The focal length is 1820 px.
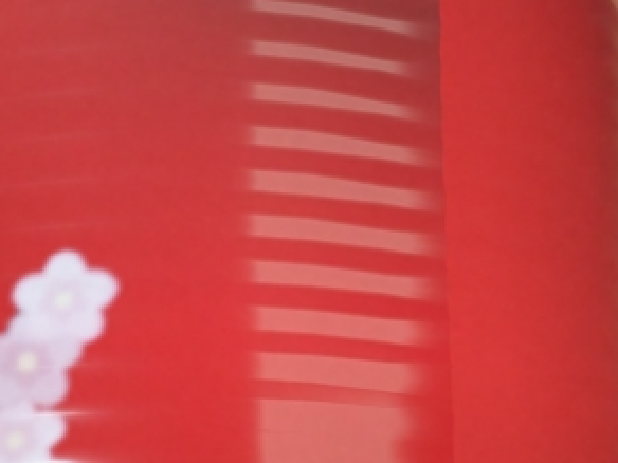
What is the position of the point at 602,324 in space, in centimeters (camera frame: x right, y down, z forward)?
(3.0, 1.0, 18.7)

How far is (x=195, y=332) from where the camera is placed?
0.16 meters

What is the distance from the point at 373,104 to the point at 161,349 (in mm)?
33

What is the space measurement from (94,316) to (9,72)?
27 millimetres

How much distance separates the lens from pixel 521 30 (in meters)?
0.19

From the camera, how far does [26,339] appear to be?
0.536 ft

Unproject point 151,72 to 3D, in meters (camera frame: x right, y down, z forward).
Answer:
(-0.015, -0.015, 0.171)

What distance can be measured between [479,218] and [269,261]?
0.02m

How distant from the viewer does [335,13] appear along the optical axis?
0.580 feet

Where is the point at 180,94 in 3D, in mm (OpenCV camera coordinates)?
(-12, -13, 171)

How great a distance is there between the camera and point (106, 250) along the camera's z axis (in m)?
0.17

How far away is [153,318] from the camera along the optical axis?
162 mm

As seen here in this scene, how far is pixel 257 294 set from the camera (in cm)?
16.4

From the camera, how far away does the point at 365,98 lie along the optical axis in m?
0.17

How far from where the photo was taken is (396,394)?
0.541ft

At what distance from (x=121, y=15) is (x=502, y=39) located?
0.129 ft
